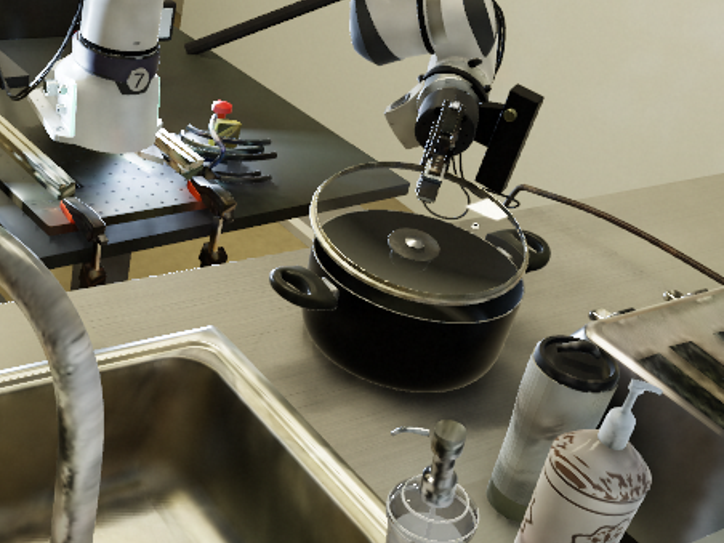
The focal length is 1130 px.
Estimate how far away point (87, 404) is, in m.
0.640
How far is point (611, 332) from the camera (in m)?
1.089
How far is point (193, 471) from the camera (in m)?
1.304
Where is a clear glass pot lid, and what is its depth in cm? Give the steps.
Pixel: (449, 249)
Endpoints: (310, 202), (526, 264)
Span in the image = √((526 − 310)² + (264 − 202)²) = 225 px
Real span ≈ 24.9 cm
Distance from the camera = focal length × real span ÷ span in the image = 1130 × 24.9 ÷ 225 = 125.1 cm
